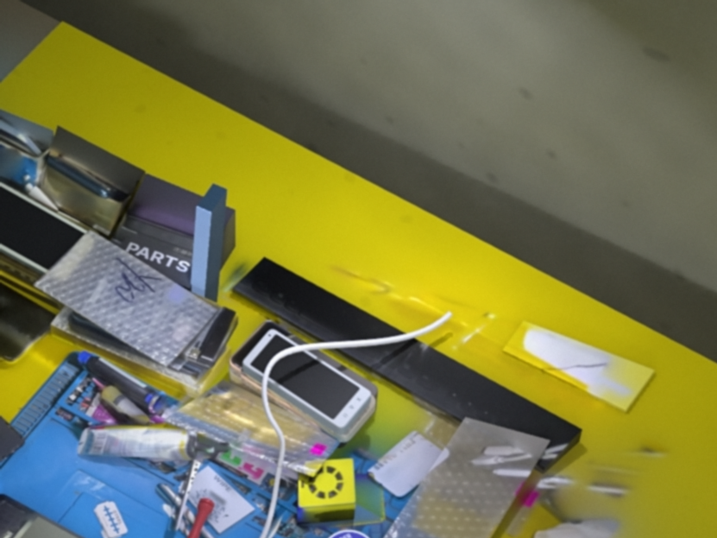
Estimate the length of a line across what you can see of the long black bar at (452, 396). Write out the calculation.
Physical size ~ 6.2 cm
Edges: (441, 415), (469, 367)
Size in the image = sqrt((469 - 441)**2 + (415 - 367)**2) = 56 px
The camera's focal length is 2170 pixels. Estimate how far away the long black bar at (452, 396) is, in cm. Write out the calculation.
Distance = focal length * physical size / size in the image = 2170 * 6.2 / 56 = 240.2 cm
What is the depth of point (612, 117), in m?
2.40
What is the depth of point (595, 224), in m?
2.56
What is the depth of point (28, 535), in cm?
222.0
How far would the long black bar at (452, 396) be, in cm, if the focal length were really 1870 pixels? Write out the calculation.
Distance = focal length * physical size / size in the image = 1870 * 6.2 / 56 = 207.0 cm
